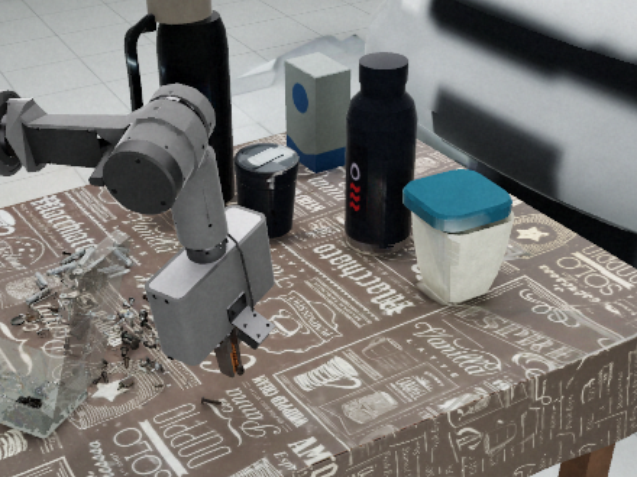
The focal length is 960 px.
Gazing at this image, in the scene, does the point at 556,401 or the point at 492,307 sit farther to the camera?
the point at 492,307

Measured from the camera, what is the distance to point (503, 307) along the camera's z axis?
44.58 inches

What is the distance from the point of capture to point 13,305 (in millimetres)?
1137

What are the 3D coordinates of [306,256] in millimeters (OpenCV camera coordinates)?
(-16, 23, 1233)

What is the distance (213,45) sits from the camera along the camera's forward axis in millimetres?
1219

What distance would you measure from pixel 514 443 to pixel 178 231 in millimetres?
454

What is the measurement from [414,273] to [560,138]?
0.96 metres

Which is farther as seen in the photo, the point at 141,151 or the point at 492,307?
the point at 492,307

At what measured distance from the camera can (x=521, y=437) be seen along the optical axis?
1046 millimetres

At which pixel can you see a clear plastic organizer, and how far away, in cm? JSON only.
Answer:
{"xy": [65, 383], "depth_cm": 88.6}

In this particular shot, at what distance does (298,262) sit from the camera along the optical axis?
1.22 metres

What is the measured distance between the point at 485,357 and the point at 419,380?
8.5 cm

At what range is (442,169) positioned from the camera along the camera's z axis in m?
1.44

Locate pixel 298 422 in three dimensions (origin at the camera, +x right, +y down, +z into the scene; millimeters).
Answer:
(-20, 186, 955)

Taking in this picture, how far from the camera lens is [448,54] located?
2.36 meters

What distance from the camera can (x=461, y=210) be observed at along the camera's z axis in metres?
1.06

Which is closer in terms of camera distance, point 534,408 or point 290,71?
point 534,408

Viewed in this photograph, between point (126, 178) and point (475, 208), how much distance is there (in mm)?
473
